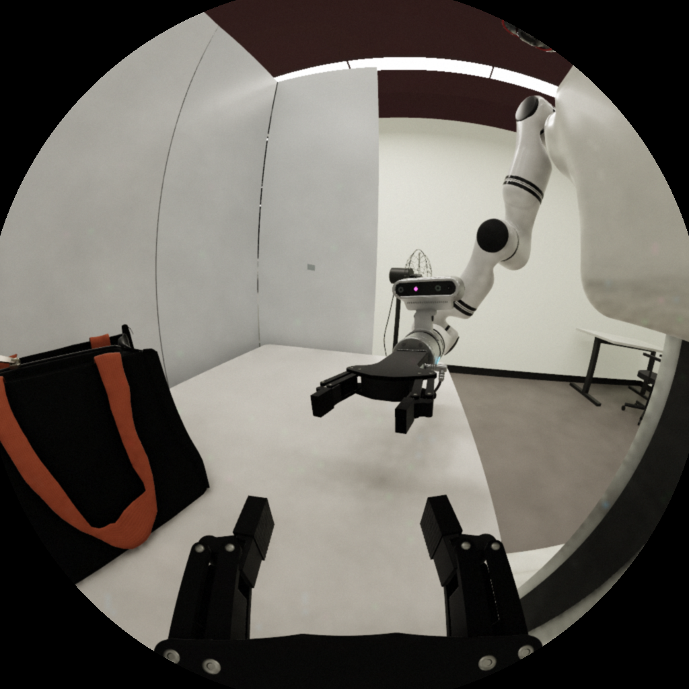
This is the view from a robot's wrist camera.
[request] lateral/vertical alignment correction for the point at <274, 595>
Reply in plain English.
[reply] In its own frame, the gripper should go toward the point at <274, 595> by 2.2 in to the left and 5.1 in down.
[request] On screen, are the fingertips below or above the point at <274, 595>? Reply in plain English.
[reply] In the picture, the fingertips are above the point at <274, 595>.
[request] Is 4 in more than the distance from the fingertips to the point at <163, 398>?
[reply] No.
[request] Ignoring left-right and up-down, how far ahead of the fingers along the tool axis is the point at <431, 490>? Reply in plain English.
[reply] The remaining forward travel before the fingers are even with the point at <431, 490> is 5.3 in.
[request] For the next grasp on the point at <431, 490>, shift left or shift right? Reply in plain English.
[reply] To line up with the point at <431, 490>, the gripper must shift right.
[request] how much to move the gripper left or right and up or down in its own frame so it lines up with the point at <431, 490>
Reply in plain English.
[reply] Aligning the claw with the point at <431, 490> in gripper coordinates takes 3.9 in to the right and 5.1 in down.
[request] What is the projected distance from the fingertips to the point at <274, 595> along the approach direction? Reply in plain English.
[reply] Moving straight along its axis, the tool tip reaches the level of the point at <274, 595> after 0.3 in.
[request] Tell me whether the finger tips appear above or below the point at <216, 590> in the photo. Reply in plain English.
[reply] In the photo, the finger tips are above the point at <216, 590>.
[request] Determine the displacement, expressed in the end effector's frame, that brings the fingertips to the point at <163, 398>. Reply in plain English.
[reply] The fingertips will meet the point at <163, 398> after a gripper-frame move of 7.3 in to the left, 0.5 in down and 4.8 in forward.
